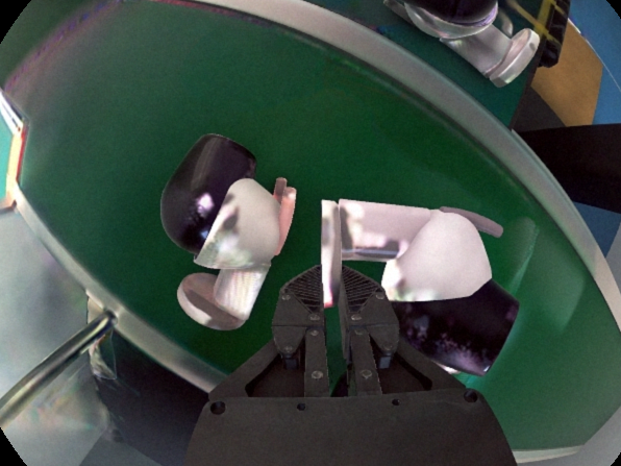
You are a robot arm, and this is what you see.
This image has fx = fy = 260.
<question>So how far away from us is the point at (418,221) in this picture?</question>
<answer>163 mm.</answer>
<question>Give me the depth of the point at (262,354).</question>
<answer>97 mm.</answer>
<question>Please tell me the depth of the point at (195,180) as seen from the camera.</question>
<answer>173 mm.</answer>
